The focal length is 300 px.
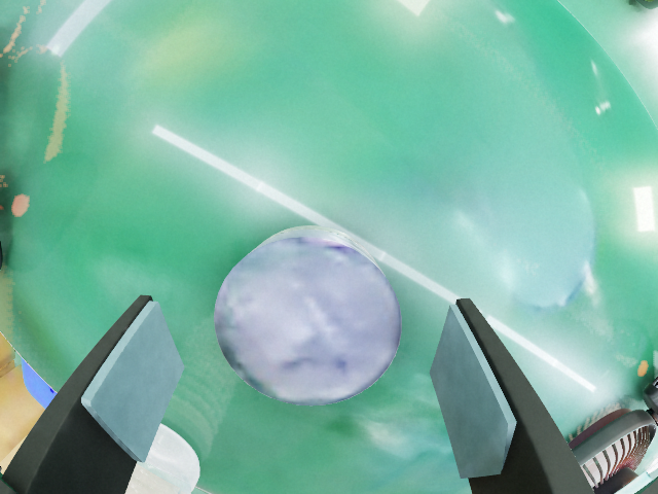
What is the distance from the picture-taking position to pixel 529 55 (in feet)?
0.336

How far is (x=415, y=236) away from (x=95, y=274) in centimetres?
16.3

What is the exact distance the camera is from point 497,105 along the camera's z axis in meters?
0.109

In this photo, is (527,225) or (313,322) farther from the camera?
(527,225)

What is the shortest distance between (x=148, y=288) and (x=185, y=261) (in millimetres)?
27

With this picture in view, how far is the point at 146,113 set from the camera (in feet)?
0.357

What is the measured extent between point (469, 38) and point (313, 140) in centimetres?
9.0

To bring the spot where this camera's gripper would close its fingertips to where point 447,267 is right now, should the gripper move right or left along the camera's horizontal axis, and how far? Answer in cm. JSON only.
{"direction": "right", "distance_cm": 6.1}

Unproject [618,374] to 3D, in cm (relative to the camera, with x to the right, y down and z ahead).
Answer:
(23.7, 10.4, 14.2)

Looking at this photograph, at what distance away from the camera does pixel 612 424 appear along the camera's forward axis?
4.97 inches

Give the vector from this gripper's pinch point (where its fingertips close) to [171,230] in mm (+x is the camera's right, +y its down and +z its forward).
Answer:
(-62, -36, 39)

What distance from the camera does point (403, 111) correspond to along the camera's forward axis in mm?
110

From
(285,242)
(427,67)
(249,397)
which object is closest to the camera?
(285,242)

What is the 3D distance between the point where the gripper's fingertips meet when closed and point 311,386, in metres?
0.024

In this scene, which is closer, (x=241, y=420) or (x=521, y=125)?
(x=521, y=125)

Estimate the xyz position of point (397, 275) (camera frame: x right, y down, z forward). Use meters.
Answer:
(0.029, 0.012, 0.123)

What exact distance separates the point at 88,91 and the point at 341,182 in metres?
0.145

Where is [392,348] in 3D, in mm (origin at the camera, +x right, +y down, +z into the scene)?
(21, 33, 91)

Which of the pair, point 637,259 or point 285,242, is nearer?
point 285,242

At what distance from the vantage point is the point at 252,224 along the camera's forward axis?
11.9cm

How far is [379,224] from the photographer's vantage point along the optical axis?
0.391 feet

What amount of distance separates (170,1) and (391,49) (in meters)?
0.114

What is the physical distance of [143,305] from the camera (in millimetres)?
70

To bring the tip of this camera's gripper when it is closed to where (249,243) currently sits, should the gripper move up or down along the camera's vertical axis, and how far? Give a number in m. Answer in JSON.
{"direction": "up", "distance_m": 0.030}

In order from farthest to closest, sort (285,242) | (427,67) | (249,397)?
(249,397) > (427,67) > (285,242)

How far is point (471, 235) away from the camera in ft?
0.394

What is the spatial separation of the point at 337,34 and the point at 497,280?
0.133 m
